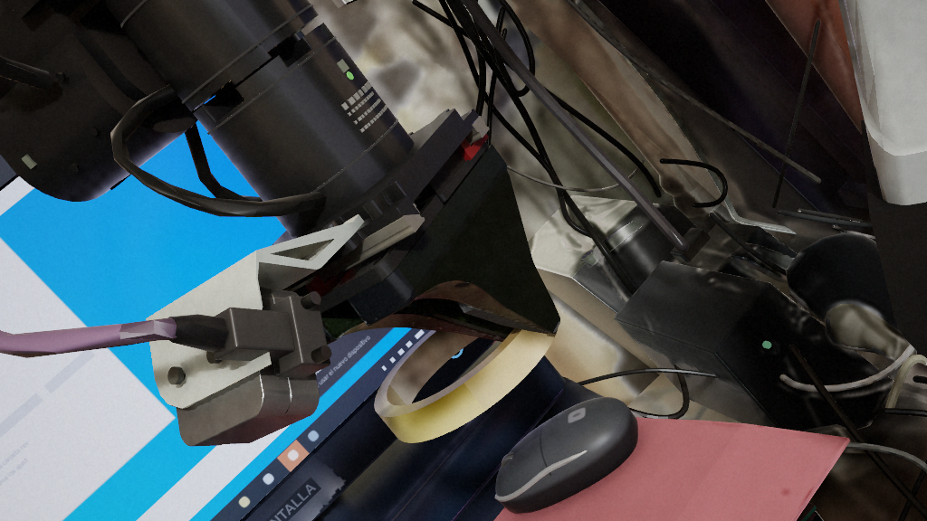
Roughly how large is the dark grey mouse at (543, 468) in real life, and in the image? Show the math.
Actual size: about 9.6 cm
Endpoints: (495, 499), (632, 413)
Apparent size = sqrt((632 - 495)^2 + (499 - 413)^2) = 162 px
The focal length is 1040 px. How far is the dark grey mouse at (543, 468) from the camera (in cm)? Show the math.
Distance = focal length * actual size / apparent size = 1040 * 9.6 / 162 = 61.6 cm
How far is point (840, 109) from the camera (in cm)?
79.0
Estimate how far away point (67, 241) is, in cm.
63.0
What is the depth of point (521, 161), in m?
1.018
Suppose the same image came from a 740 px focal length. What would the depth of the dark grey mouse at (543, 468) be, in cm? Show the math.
Distance = focal length * actual size / apparent size = 740 * 9.6 / 162 = 43.9 cm
